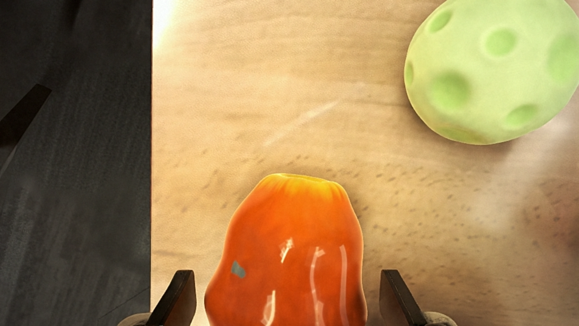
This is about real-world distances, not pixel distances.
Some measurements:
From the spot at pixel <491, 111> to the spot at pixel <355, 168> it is 7.8cm.
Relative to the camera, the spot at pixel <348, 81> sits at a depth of 17.5cm.
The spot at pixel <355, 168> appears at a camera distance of 18.6cm.
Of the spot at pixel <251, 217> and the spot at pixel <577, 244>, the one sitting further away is the spot at pixel <577, 244>.
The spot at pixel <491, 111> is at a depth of 12.0cm.
